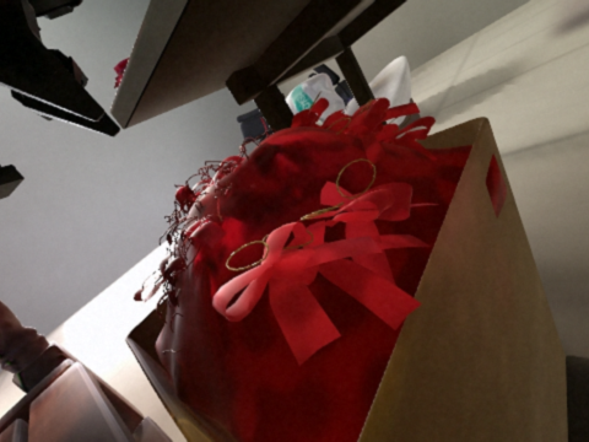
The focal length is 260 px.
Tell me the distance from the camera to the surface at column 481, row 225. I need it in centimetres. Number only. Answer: 18.6
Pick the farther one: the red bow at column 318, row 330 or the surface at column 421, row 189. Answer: surface at column 421, row 189
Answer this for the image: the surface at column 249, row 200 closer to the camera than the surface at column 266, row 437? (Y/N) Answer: N
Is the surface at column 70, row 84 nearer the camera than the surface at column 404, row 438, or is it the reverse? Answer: surface at column 404, row 438
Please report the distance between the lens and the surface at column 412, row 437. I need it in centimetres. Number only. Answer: 9.8
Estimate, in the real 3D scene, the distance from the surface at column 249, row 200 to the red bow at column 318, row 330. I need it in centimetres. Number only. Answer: 9.6
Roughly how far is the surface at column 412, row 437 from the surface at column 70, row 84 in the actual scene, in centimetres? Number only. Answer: 27.3
